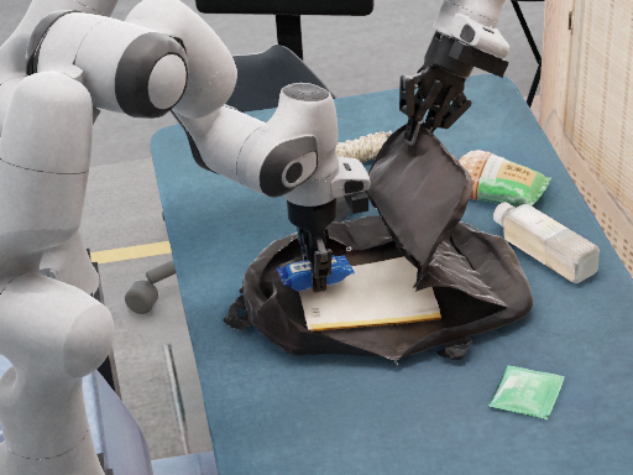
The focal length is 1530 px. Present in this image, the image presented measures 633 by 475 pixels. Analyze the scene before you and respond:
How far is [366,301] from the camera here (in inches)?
94.40

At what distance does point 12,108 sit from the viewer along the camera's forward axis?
1.80 meters

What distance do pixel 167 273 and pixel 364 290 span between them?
4.185 feet

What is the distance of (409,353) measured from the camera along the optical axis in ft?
7.49

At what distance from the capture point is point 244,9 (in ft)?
11.93

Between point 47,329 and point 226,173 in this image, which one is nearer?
point 47,329

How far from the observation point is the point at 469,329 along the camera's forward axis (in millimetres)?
2304

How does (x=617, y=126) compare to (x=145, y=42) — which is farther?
(x=617, y=126)

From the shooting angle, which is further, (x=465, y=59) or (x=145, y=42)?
(x=465, y=59)

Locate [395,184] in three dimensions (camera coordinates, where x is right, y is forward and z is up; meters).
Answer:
(0.119, 2.331, 0.080)

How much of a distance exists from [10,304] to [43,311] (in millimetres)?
48

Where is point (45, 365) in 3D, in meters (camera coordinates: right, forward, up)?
(-0.323, 1.825, -0.152)

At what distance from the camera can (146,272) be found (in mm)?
3617

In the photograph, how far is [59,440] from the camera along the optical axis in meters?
1.95

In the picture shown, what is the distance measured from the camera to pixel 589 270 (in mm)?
2430

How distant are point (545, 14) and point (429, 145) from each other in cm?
122.6

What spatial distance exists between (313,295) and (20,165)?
72.8cm
